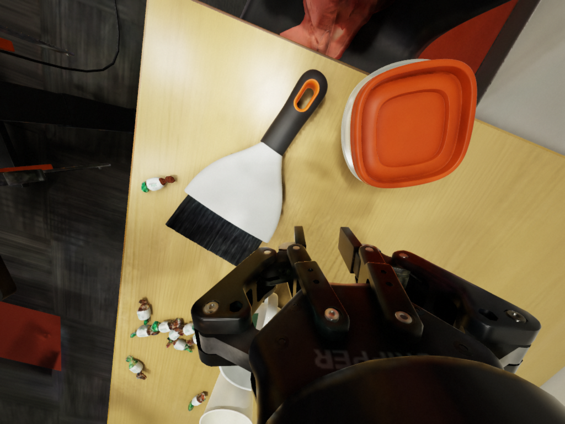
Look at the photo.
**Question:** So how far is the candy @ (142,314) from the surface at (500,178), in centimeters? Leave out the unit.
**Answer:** 63.7

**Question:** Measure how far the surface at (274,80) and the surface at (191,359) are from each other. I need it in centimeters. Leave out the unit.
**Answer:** 55.7

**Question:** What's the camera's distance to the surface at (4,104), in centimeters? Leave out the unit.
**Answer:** 36.1

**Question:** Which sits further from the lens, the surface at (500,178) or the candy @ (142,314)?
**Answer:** candy @ (142,314)

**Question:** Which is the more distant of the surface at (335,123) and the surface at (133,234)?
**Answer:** surface at (133,234)

